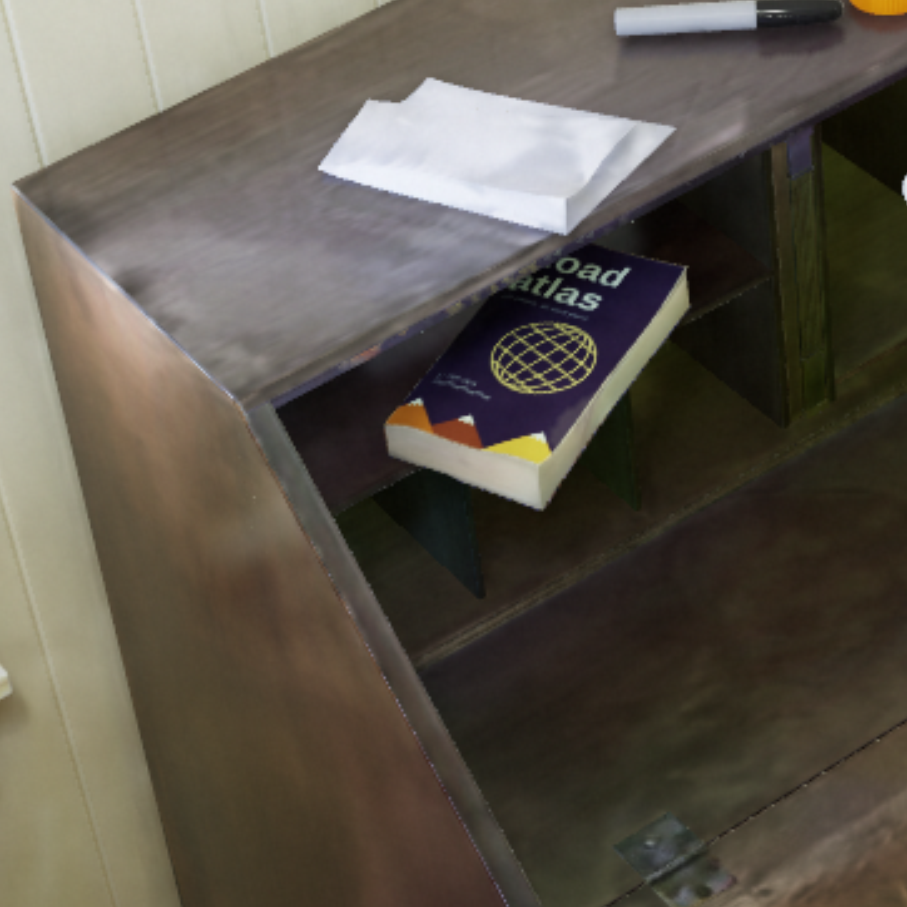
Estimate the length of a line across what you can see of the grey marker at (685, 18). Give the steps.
Physical size ≈ 8.6 cm
Endpoints: (616, 22), (756, 14)
Size in pixels = √((756 - 616)² + (22 - 14)²) = 140 px
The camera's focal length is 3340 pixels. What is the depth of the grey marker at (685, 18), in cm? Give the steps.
Distance from the camera = focal length × physical size / size in pixels = 3340 × 8.6 / 140 = 205.2 cm
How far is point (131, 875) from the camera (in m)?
2.422
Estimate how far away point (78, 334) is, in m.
2.032
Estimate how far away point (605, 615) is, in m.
2.036
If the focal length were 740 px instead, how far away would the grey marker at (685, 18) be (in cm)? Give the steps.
Distance from the camera = focal length × physical size / size in pixels = 740 × 8.6 / 140 = 45.5 cm
